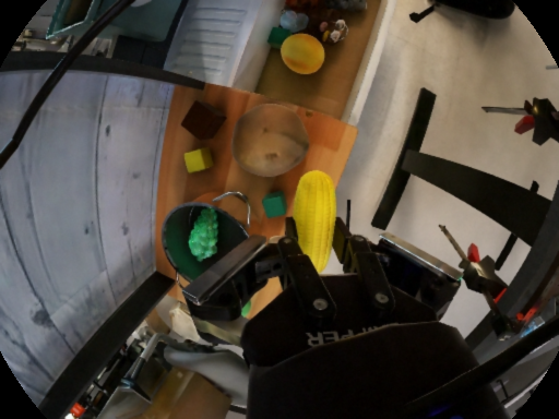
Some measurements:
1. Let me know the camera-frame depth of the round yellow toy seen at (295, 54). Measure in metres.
Its depth is about 0.24 metres.
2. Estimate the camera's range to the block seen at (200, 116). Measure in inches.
Looks like 8 inches.
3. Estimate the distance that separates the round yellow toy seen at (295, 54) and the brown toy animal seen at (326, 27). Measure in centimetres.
roughly 7 centimetres
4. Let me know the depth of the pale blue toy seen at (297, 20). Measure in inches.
Depth: 9 inches.
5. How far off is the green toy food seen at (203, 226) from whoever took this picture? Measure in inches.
Around 11 inches.
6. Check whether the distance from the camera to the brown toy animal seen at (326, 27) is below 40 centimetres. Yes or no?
yes
